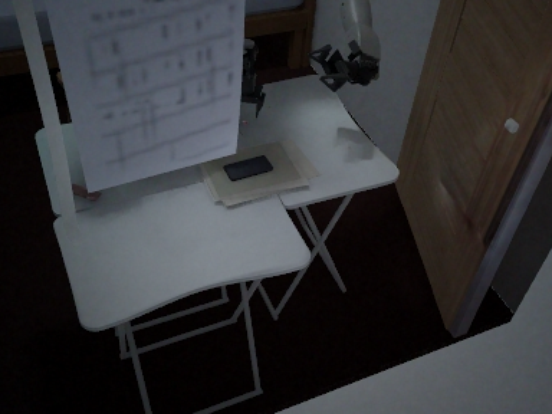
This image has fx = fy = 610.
- Say which is more distant from the camera: the white hanging strip seen at 20,6 or the phone seen at 246,166.
- The phone
- Say which is more distant from the camera: the spot at 35,58 or the spot at 331,86.
- The spot at 331,86
- Camera distance of the spot at 239,25?
- 1.003 m
- What's the camera's distance to the spot at 99,160?
- 1.084 m
- Range to the spot at 203,135?
- 1.148 m
- Please verify whether the lens is less than 2 m from the spot at 150,111.
- Yes
